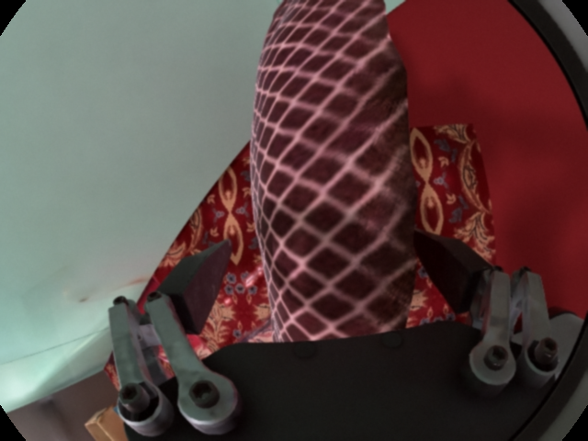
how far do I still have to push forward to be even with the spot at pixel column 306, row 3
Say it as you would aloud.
Nine millimetres
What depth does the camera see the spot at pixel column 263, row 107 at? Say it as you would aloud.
One hundred twenty millimetres
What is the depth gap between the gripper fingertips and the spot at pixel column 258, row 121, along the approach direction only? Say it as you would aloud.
Twelve millimetres
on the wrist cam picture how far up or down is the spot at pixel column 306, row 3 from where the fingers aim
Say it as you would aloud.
Up: one hundred thirty-nine millimetres
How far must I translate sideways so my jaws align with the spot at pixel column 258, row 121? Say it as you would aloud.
Left: thirty-six millimetres
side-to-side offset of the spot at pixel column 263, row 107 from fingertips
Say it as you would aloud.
Left: thirty-two millimetres
